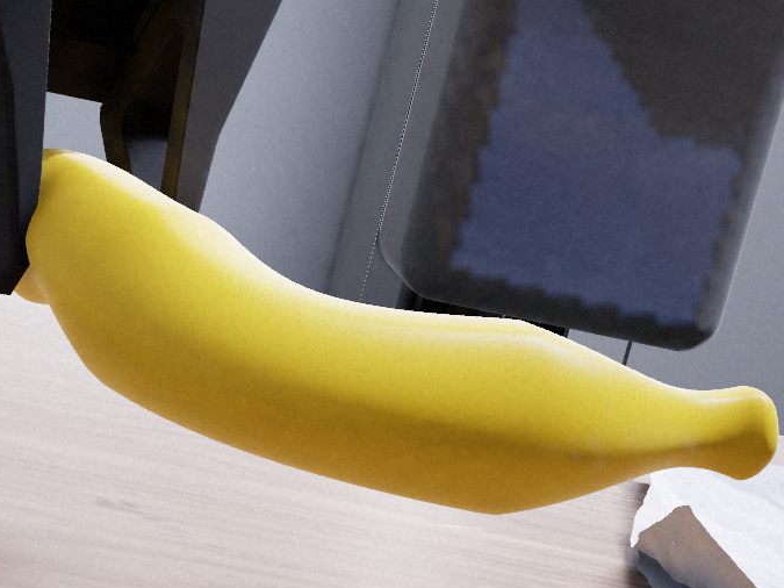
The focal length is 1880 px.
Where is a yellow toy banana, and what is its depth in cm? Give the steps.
Position in the image: (542, 444)
Edges: (27, 254), (650, 472)
Apparent span = √((650 - 27)² + (472 - 254)²) = 660 px
Actual span ≈ 11.6 cm
Depth = focal length × actual span / apparent span = 1880 × 11.6 / 660 = 33.0 cm
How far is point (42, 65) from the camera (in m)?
0.366
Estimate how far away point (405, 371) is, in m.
0.306
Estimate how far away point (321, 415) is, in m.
0.304
